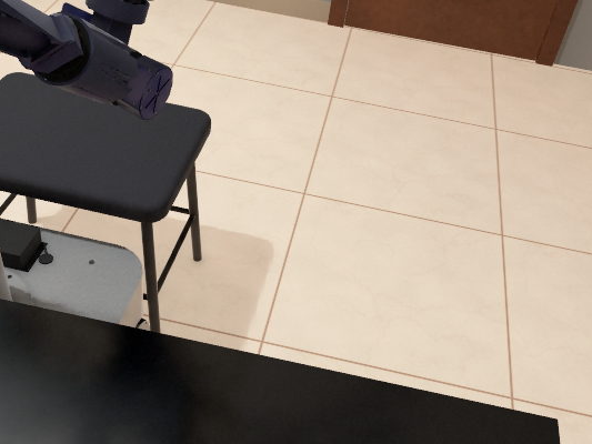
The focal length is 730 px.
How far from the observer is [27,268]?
4.546ft

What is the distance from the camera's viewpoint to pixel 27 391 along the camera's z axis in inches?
27.65

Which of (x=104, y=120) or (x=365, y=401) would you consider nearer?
(x=365, y=401)

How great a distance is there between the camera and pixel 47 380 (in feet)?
2.345

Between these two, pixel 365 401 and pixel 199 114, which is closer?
pixel 365 401

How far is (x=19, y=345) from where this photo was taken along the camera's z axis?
2.434 ft

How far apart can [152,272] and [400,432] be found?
35.76 inches

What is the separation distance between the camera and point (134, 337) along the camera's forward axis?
76.8cm

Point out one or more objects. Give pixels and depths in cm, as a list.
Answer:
- stool [113,157]: 148.0 cm

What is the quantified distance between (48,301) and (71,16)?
0.821 metres

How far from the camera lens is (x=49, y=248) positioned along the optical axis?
4.725 ft

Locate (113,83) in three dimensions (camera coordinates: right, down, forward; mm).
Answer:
(-171, -130, 679)

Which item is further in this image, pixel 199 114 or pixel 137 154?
pixel 199 114

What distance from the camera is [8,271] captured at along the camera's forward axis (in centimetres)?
136.6

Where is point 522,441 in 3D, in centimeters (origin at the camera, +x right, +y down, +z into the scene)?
(22.7, 21.9, 73.2)

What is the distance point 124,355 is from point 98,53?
30.8 centimetres

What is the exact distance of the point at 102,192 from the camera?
1390 mm

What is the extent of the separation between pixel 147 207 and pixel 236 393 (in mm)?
715
